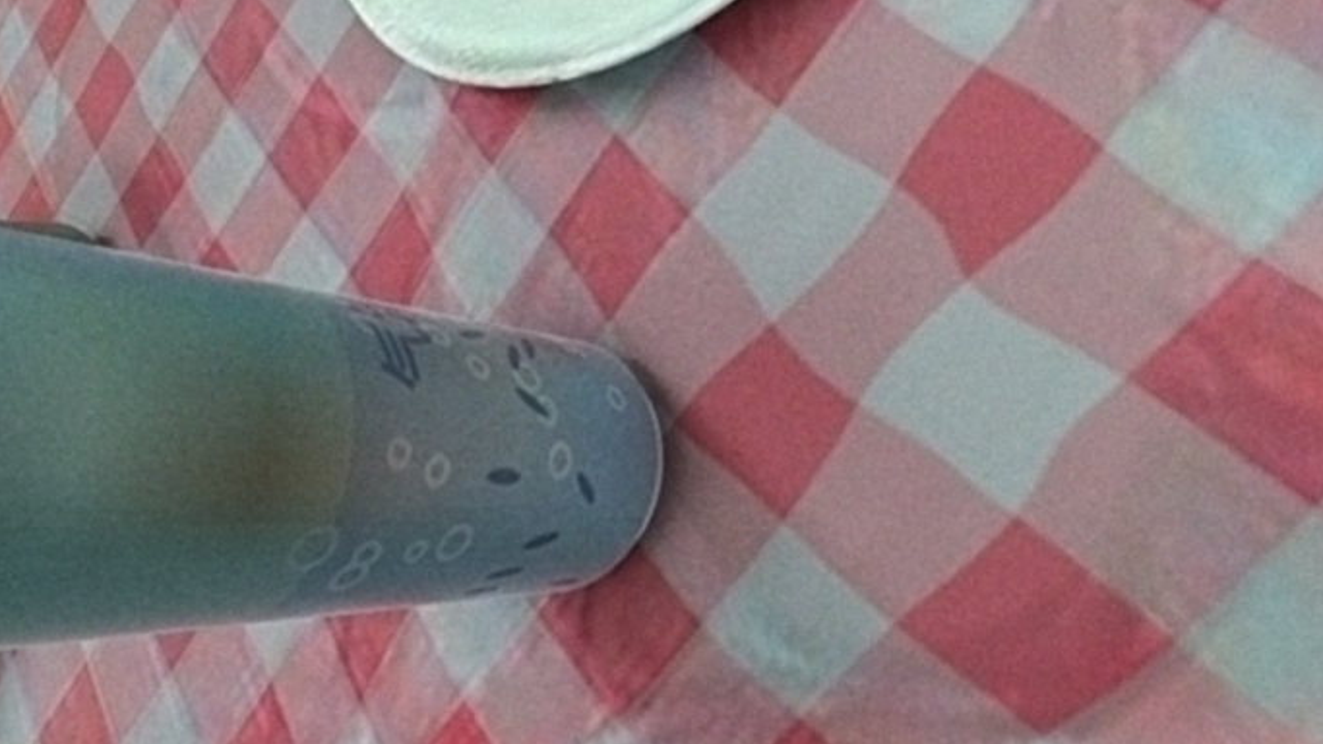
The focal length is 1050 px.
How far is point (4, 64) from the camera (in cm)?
46.3
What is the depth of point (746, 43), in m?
0.240
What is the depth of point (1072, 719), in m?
0.171
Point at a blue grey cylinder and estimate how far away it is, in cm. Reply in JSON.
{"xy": [256, 475], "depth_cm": 14.1}
